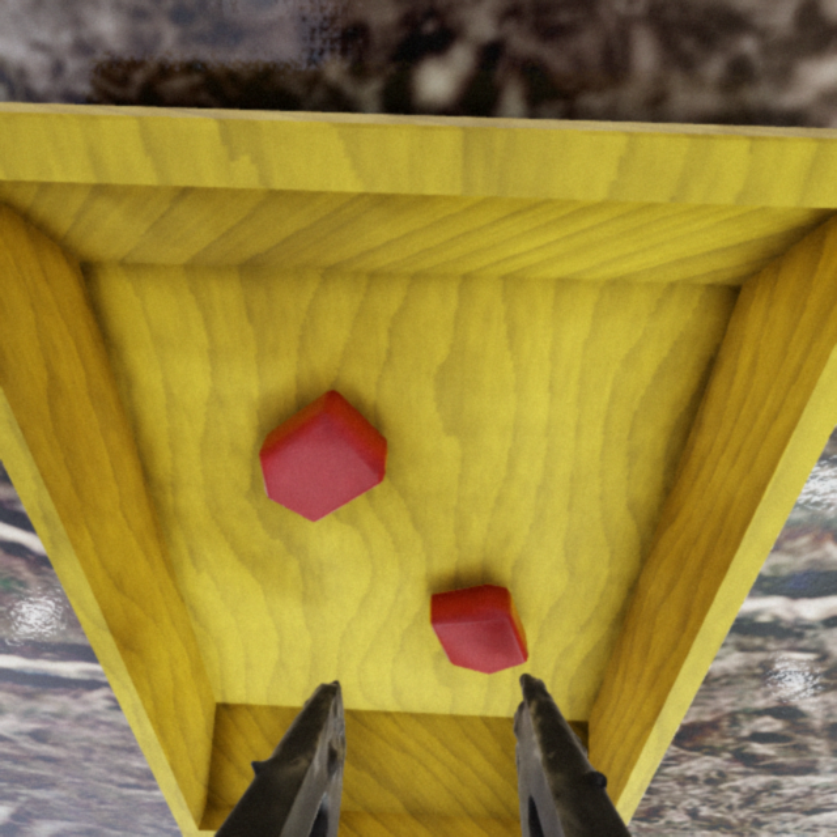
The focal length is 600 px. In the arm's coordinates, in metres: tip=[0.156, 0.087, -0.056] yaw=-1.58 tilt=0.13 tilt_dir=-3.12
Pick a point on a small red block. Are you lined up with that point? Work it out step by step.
Small red block: pixel (479, 632)
Going straight down, the gripper lands at: (432, 627)
Offset right in the image ≈ 0.009 m
Offset up in the image ≈ 0.009 m
Image right, in the arm's axes = (cos(yaw), sin(yaw)) = (cos(-1.58), sin(-1.58)) = (-0.009, -1.000)
Image up, in the arm's axes = (-sin(yaw), cos(yaw)) = (1.000, -0.009)
Move = offset right * image right + offset up * image up = 0.009 * (-0.009, -1.000) + 0.009 * (1.000, -0.009) = (0.009, -0.009) m
New position = tip + move = (0.156, 0.087) + (0.009, -0.009) = (0.165, 0.078) m
Length of the move = sqrt(0.009^2 + (-0.009)^2) = 0.013 m
Lined up (within 0.02 m)? 0.013 < 0.02, so yes
